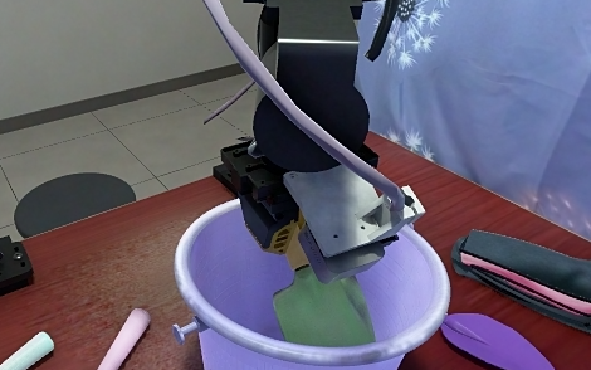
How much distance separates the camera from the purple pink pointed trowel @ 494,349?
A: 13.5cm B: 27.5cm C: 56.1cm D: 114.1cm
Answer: C
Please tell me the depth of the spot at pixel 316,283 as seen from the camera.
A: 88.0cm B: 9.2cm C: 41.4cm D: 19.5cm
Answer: C
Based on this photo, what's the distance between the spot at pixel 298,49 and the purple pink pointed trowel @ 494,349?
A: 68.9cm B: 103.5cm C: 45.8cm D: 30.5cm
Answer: C
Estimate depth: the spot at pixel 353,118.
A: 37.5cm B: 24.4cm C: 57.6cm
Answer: B
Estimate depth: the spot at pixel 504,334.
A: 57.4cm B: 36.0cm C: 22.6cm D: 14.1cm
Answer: A
